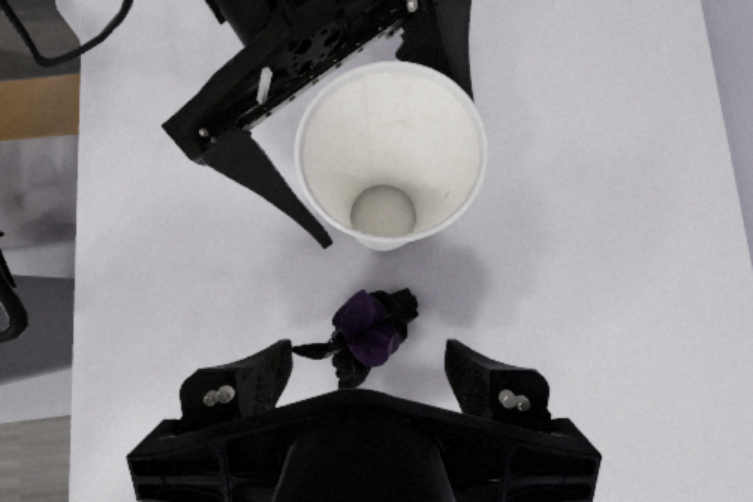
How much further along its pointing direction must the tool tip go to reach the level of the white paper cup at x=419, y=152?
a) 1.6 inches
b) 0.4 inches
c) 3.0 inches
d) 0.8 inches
d) 0.8 inches
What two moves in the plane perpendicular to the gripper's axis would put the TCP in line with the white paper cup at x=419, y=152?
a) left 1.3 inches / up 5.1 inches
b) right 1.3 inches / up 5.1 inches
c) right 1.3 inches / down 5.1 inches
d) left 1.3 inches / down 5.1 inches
b) right 1.3 inches / up 5.1 inches
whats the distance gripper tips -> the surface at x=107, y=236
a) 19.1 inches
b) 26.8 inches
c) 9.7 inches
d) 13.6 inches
c) 9.7 inches
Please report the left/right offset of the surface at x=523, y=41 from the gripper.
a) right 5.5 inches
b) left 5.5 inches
a) right 5.5 inches
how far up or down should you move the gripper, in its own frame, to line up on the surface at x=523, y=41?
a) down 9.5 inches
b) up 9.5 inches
b) up 9.5 inches
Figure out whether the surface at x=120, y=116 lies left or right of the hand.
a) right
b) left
b) left
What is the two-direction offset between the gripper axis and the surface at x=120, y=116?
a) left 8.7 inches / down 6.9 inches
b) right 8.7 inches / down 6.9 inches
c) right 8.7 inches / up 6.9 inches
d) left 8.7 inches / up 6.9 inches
d) left 8.7 inches / up 6.9 inches
